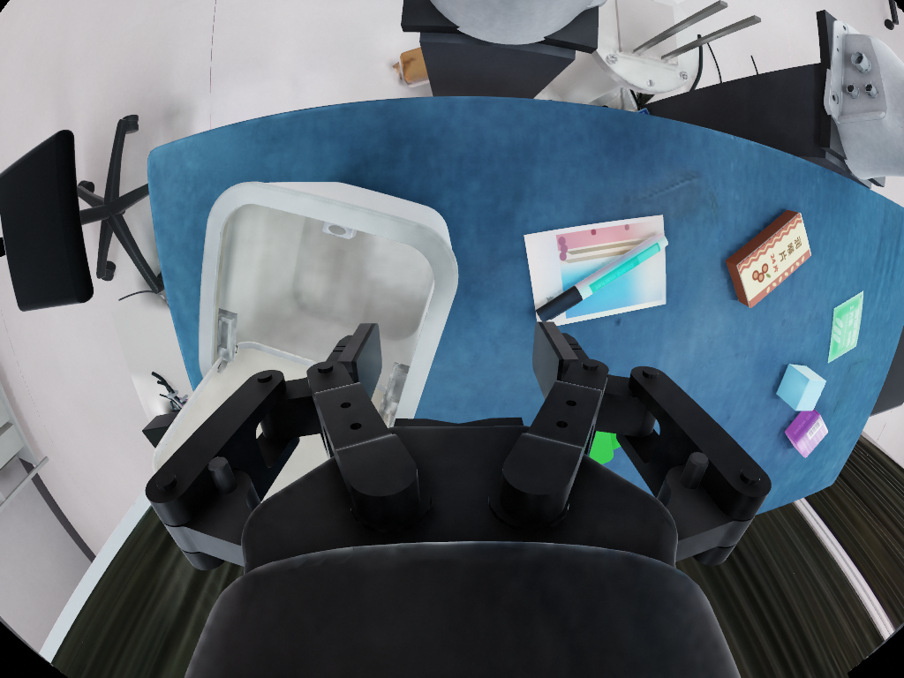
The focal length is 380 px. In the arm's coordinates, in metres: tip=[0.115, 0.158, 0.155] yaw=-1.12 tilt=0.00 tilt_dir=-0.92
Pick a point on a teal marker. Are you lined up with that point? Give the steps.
Teal marker: pixel (641, 252)
Spot straight below the gripper: (454, 251)
Gap right in the image ≈ 0.174 m
Gap up in the image ≈ 0.007 m
Image right, in the arm's axes = (cos(yaw), sin(yaw)) = (cos(-1.12), sin(-1.12)) = (0.436, -0.900)
Image up, in the arm's axes = (-sin(yaw), cos(yaw)) = (0.900, 0.436)
Move = gap right * image right + gap up * image up = 0.174 * (0.436, -0.900) + 0.007 * (0.900, 0.436) = (0.082, -0.154) m
New position = tip + move = (0.115, 0.158) + (0.082, -0.154) = (0.197, 0.004) m
Distance to move = sqrt(0.082^2 + (-0.154)^2) = 0.174 m
Lined up (within 0.02 m)? 0.174 >= 0.02, so no
